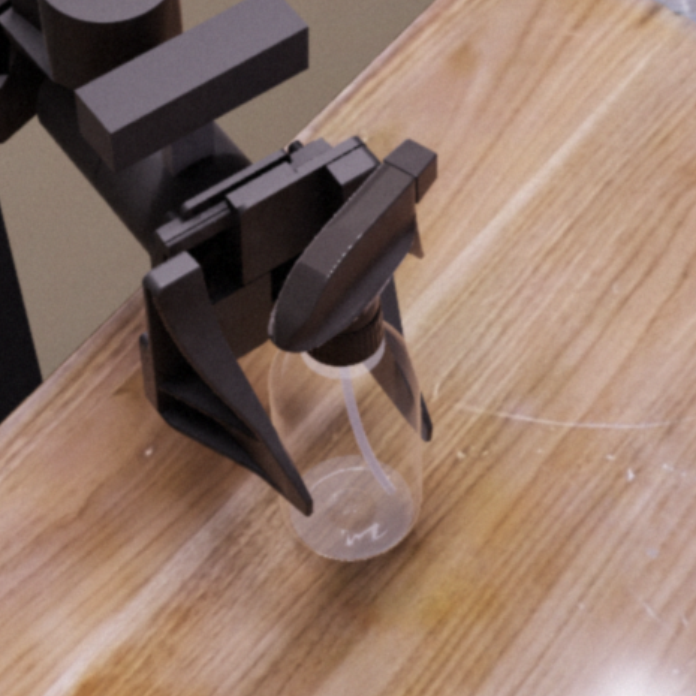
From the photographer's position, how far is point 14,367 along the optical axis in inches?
59.60

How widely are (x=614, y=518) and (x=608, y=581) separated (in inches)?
1.23

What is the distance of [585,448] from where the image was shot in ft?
3.399

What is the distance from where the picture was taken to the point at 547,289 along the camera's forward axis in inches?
42.81

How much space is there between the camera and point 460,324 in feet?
3.536

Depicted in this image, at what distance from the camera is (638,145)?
113.6 cm

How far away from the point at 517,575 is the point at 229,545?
4.84 inches

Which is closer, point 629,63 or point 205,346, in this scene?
point 205,346

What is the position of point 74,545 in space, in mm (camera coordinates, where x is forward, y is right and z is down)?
(1016, -117, 85)

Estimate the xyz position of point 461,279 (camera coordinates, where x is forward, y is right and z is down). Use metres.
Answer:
(1.093, 0.052, -0.032)

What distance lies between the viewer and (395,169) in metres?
0.884

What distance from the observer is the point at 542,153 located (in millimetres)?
1135

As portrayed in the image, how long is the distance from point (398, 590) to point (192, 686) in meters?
0.096

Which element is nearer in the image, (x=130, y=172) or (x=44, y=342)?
(x=130, y=172)

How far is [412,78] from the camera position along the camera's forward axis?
45.92 inches

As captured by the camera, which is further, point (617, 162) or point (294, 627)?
point (617, 162)

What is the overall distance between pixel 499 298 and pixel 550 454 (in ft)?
0.287
